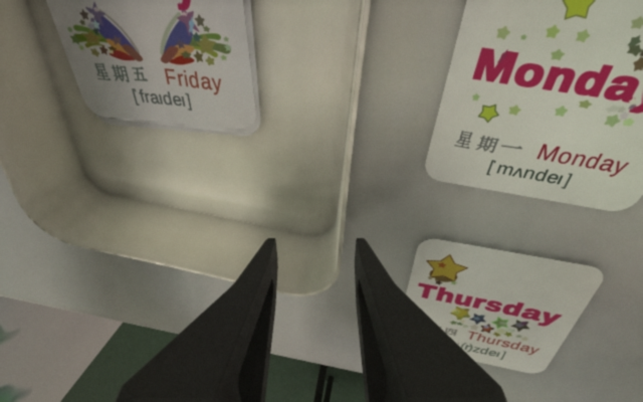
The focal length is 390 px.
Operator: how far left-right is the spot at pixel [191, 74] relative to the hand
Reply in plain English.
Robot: Taken left-right from the claw, the spot at pixel [191, 74] is located 6.0 centimeters left.
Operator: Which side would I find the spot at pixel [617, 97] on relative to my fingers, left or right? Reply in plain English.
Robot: To bring the tool in line with the spot at pixel [617, 97], nudge it right.
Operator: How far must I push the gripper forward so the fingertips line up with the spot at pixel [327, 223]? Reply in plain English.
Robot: Looking down the gripper's axis, the fingertips are behind the spot at pixel [327, 223] by 6.7 centimeters.
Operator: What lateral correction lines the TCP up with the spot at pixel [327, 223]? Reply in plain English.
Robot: Measured sideways from the fingers, the position of the spot at pixel [327, 223] is 0.5 centimeters right.
